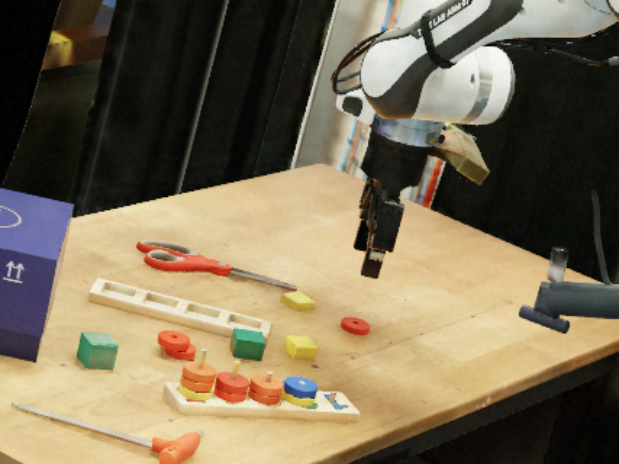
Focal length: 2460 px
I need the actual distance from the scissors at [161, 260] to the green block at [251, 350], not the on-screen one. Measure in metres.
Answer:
About 0.29 m.
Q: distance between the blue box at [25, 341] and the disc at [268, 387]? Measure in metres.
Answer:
About 0.27 m.
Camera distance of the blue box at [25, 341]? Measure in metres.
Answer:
About 2.65 m.
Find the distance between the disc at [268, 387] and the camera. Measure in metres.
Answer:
About 2.65 m.
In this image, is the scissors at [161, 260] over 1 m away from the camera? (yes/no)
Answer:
Yes.
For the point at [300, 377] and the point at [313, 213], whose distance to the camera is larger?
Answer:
The point at [313, 213].
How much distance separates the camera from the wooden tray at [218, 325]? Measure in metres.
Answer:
About 2.85 m.
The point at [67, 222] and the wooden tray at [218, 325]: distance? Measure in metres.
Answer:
About 0.23 m.
